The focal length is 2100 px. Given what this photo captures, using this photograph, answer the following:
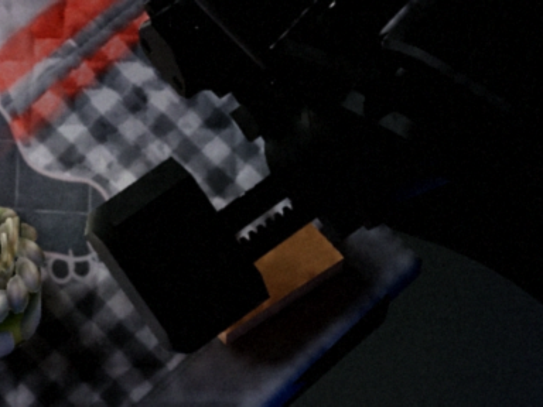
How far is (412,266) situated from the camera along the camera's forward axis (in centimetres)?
95.7

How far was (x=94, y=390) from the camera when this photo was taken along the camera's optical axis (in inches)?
36.47

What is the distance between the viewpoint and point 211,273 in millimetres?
737

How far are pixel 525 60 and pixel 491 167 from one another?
0.039m

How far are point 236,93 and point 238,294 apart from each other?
2.78 inches

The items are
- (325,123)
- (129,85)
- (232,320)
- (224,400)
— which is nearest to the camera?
(325,123)

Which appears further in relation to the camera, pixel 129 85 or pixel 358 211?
pixel 129 85

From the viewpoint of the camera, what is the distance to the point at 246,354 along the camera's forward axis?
36.83 inches

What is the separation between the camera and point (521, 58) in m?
0.573

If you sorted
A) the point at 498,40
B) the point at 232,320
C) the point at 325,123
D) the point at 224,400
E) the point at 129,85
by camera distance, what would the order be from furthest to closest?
the point at 129,85
the point at 224,400
the point at 232,320
the point at 325,123
the point at 498,40

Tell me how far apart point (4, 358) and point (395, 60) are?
0.389 m

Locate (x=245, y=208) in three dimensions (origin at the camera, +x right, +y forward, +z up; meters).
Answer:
(-0.009, 0.749, -0.002)

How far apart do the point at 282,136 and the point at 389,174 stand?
0.078 metres

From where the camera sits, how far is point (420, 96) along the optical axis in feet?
1.915

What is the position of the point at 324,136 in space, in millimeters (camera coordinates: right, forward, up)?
(17, 682, 22)

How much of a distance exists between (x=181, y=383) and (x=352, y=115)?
347 mm

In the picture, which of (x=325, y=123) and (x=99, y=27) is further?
(x=99, y=27)

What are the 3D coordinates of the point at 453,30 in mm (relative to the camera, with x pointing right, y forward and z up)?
(50, 580, 48)

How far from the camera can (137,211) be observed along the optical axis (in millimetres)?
734

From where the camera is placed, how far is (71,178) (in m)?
0.967

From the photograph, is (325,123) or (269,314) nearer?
(325,123)

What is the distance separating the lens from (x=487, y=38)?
0.577 metres

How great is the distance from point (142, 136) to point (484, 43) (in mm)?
417
